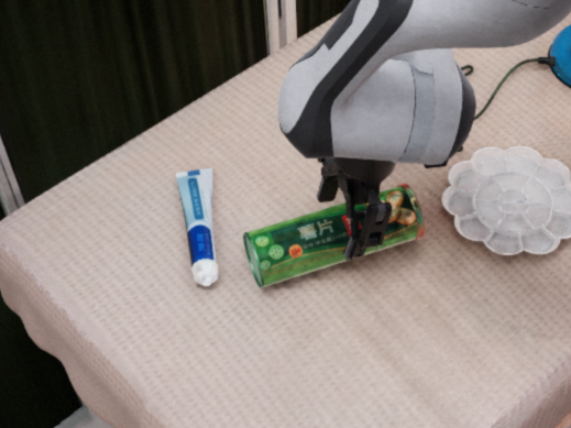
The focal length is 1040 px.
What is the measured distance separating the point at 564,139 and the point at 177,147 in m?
0.52

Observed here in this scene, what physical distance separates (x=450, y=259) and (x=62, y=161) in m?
0.61

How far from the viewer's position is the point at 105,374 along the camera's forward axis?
1.21 m

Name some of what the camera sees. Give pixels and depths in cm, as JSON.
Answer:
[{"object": "white flower shaped tray", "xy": [492, 186], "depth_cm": 132.5}, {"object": "green chips can", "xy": [307, 239], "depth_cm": 120.7}]

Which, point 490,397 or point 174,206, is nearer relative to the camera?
point 490,397

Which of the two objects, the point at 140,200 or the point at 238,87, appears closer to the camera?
the point at 140,200

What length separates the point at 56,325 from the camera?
1261 mm

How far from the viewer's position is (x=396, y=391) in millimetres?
1149

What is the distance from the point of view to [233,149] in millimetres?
1388

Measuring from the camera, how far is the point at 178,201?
4.377 ft

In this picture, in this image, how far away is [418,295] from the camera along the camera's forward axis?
4.029 ft

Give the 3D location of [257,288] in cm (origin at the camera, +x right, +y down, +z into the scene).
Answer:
(-3.3, 8.9, 124.4)

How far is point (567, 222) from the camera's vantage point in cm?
128.5

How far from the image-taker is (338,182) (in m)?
1.24

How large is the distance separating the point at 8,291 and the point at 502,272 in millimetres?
635

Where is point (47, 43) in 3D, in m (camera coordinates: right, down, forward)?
(-0.314, -0.225, 1.389)

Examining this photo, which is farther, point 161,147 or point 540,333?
point 161,147

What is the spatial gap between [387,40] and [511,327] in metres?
0.49
